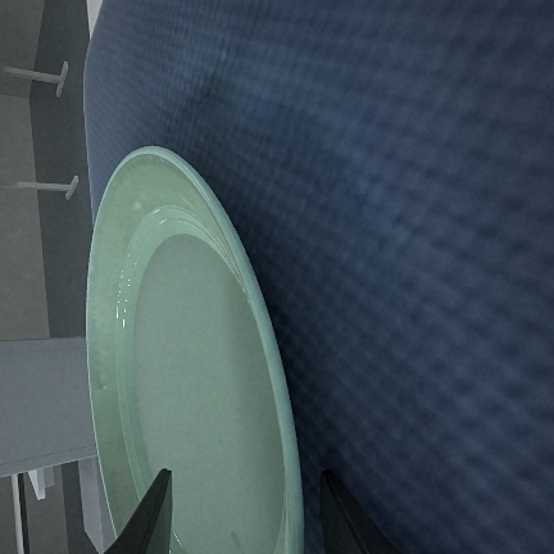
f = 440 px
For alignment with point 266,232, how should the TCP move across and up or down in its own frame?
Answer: right: 7 mm and up: 67 mm
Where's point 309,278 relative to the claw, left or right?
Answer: right
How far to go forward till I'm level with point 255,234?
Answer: roughly 32 mm
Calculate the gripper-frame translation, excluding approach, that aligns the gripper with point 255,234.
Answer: right: 4 mm and up: 67 mm
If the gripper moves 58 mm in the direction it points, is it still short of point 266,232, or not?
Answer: no
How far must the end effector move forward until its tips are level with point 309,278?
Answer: roughly 9 mm
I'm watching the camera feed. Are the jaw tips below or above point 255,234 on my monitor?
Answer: below
